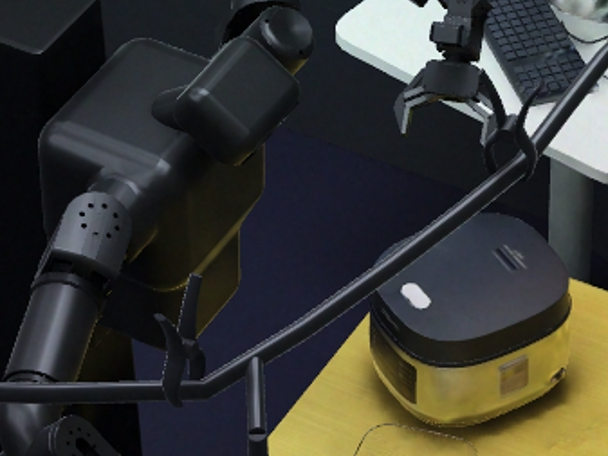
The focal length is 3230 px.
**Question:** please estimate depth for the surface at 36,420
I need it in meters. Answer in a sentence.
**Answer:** Relative to the camera, the surface at 36,420 sits at a depth of 3.8 meters.

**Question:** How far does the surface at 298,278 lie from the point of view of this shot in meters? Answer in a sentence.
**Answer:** From where the picture was taken, the surface at 298,278 is about 5.9 meters away.

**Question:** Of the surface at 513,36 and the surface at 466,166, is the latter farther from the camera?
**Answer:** Yes

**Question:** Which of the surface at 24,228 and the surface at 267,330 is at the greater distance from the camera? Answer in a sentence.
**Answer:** In terms of distance to the camera, between the surface at 24,228 and the surface at 267,330 the larger belongs to the surface at 267,330.

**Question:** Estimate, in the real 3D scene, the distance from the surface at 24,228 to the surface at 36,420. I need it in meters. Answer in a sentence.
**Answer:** The distance separating the surface at 24,228 and the surface at 36,420 is roughly 0.5 meters.

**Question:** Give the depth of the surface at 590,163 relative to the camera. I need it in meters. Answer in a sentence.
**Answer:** The surface at 590,163 is at a depth of 5.0 meters.

